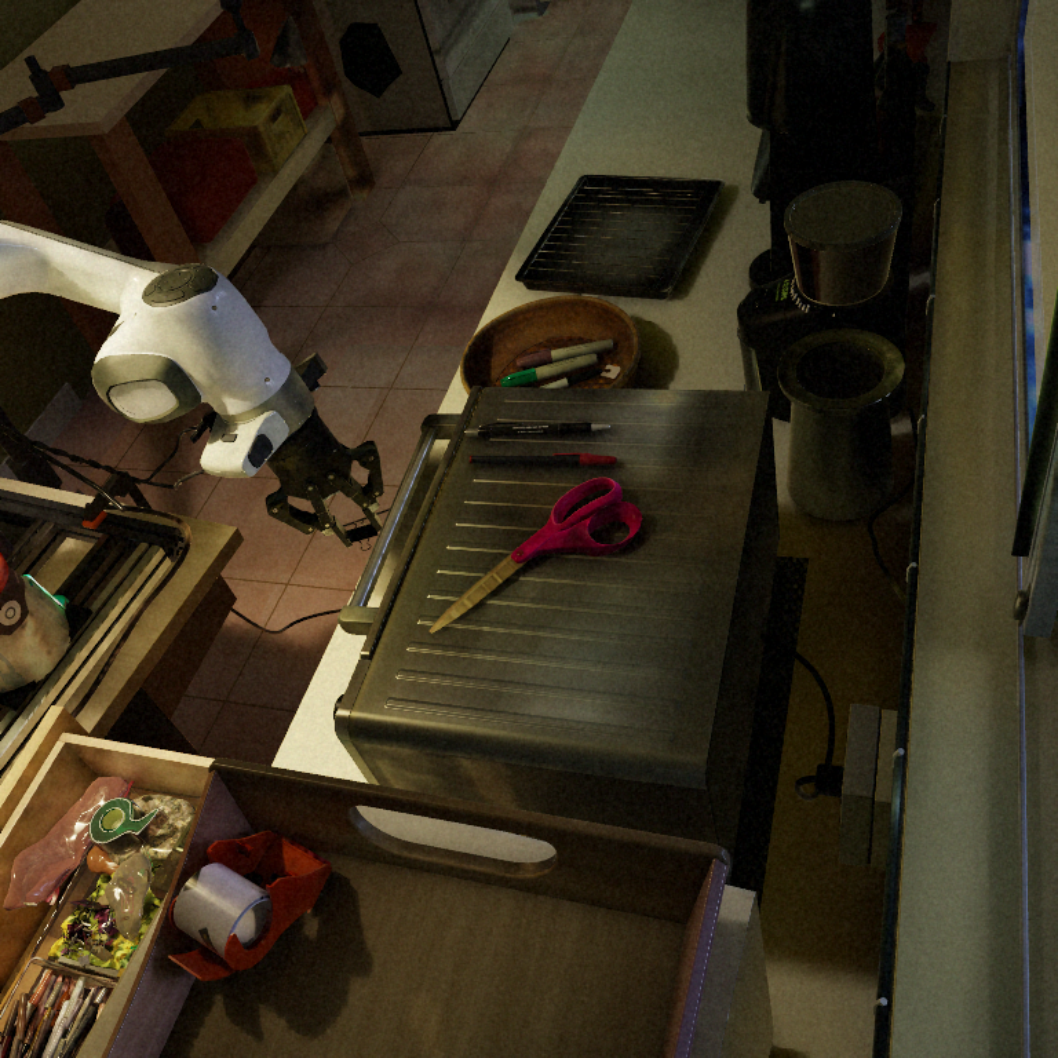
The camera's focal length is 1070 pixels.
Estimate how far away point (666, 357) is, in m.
1.49
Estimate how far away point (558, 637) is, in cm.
88.6
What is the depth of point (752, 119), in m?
1.33
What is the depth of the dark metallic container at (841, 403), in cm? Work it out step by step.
Physical size ≈ 21.5 cm
Endpoints: (841, 327), (841, 519)
Size in pixels = 519 − 327 = 192 px
Distance from the camera = focal length × physical size ÷ size in pixels = 1070 × 21.5 ÷ 192 = 119.8 cm
